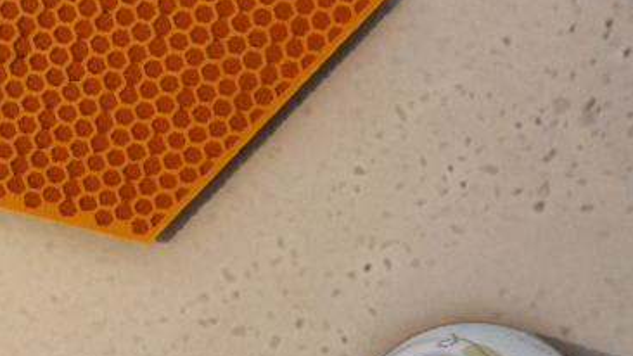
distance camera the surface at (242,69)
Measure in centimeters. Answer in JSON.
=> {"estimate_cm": 29.8}
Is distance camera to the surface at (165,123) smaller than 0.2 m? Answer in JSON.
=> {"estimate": false}
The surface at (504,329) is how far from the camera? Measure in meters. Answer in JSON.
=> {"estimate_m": 0.309}
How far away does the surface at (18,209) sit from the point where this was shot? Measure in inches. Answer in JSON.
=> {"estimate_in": 12.2}
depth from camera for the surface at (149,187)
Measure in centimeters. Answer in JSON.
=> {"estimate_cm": 30.9}
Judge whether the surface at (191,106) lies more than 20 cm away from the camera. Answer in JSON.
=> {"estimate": true}
